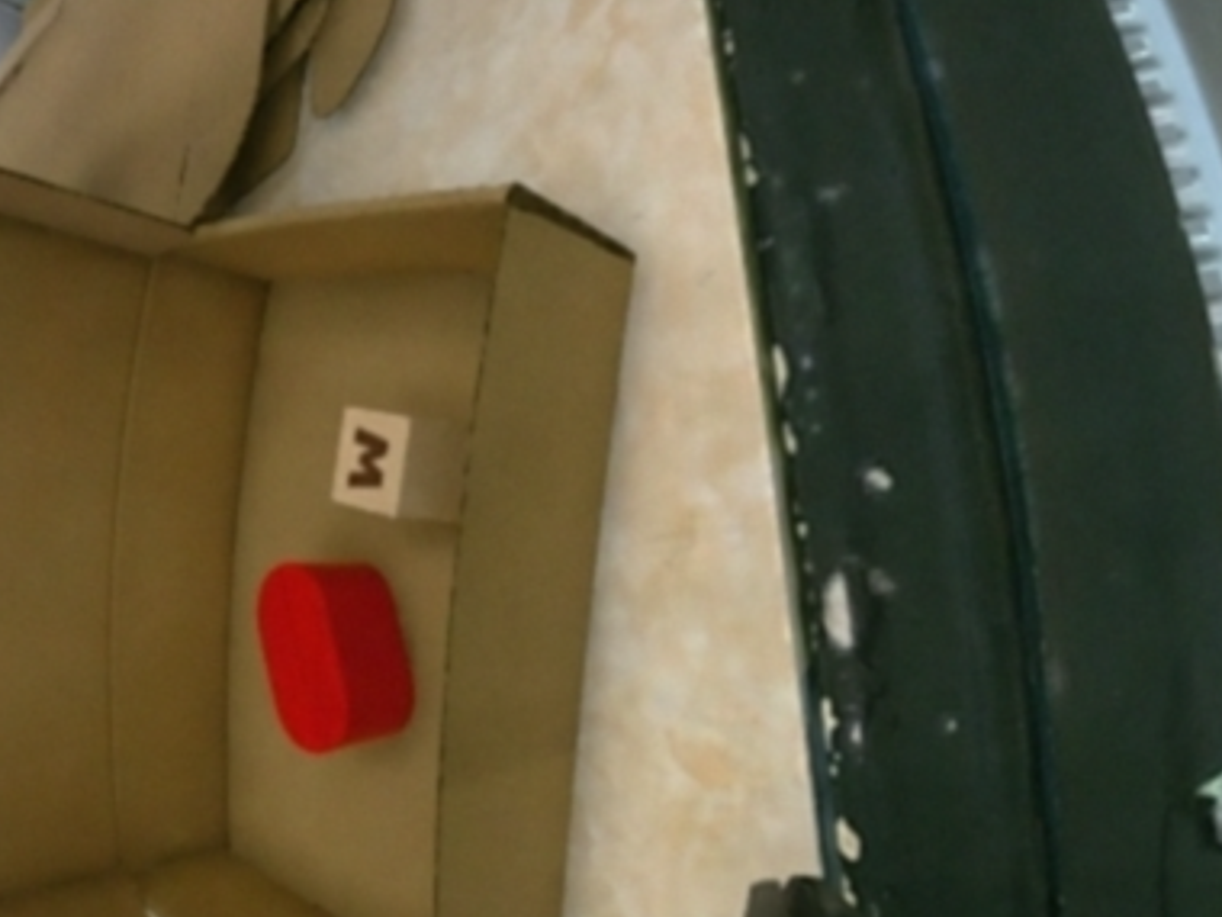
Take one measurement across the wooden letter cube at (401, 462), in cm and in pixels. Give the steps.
Physical size ≈ 2.9 cm
Edges: (393, 517), (409, 418)
Size in the image = sqrt((409 - 393)^2 + (517 - 418)^2) = 100 px
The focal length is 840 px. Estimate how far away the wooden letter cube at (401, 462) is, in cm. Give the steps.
Depth = focal length * physical size / size in the image = 840 * 2.9 / 100 = 24.4 cm
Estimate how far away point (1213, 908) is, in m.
0.16
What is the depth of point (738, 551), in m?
0.23
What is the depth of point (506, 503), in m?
0.20
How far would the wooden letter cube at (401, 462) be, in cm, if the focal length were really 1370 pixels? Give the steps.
Depth = focal length * physical size / size in the image = 1370 * 2.9 / 100 = 39.7 cm
